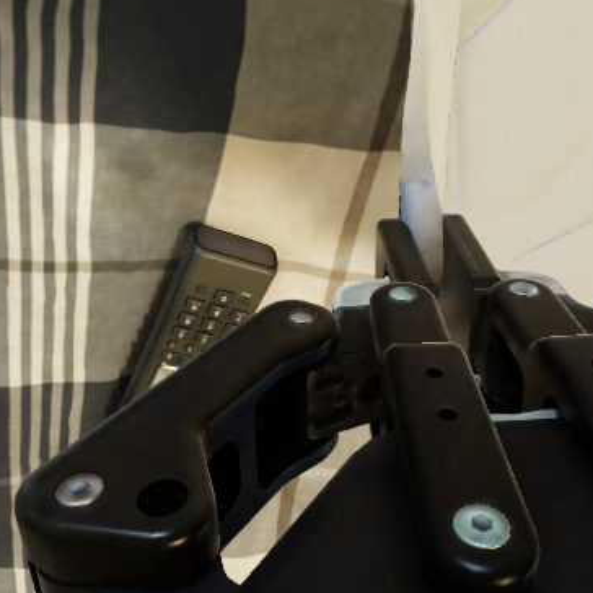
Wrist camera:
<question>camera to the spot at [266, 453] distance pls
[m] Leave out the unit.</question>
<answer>0.125</answer>
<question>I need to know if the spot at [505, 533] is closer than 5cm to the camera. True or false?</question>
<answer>False</answer>
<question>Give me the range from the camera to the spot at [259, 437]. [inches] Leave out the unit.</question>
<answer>5.0</answer>
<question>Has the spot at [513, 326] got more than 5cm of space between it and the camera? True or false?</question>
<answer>True</answer>
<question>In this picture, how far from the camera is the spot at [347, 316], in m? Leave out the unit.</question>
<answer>0.132</answer>
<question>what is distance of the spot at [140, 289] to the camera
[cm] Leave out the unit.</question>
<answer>39.7</answer>
